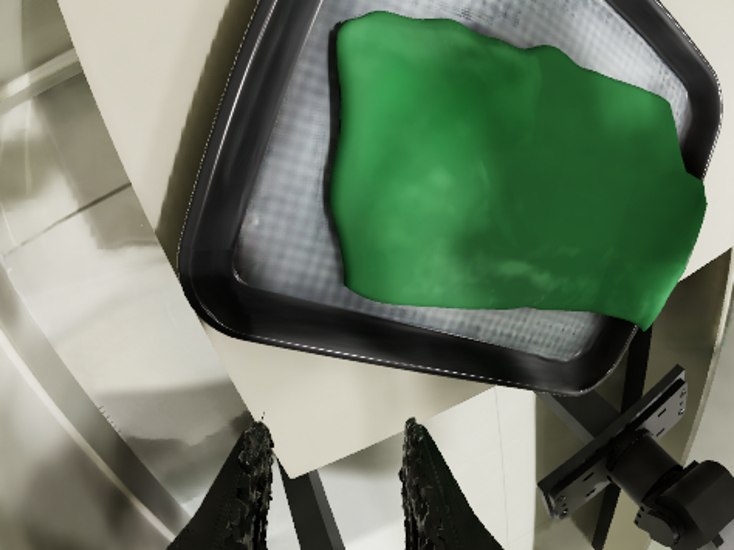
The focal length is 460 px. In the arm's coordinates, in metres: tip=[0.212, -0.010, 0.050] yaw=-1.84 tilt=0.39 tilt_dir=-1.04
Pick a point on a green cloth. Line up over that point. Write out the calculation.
Green cloth: at (508, 134)
Going straight down, the gripper lands at: (283, 306)
Gap right in the image ~ 0.092 m
Gap up in the image ~ 0.068 m
Image right, in the arm's axes = (cos(yaw), sin(yaw)) = (cos(-1.84), sin(-1.84)) = (-0.266, -0.964)
Image up, in the arm's axes = (-sin(yaw), cos(yaw)) = (0.964, -0.266)
Move = gap right * image right + gap up * image up = 0.092 * (-0.266, -0.964) + 0.068 * (0.964, -0.266) = (0.041, -0.107) m
Target = tip + move = (0.212, -0.010) + (0.041, -0.107) = (0.253, -0.117) m
Distance to move = sqrt(0.041**2 + (-0.107)**2) = 0.115 m
Lined up already (within 0.02 m)? 0.115 >= 0.02, so no
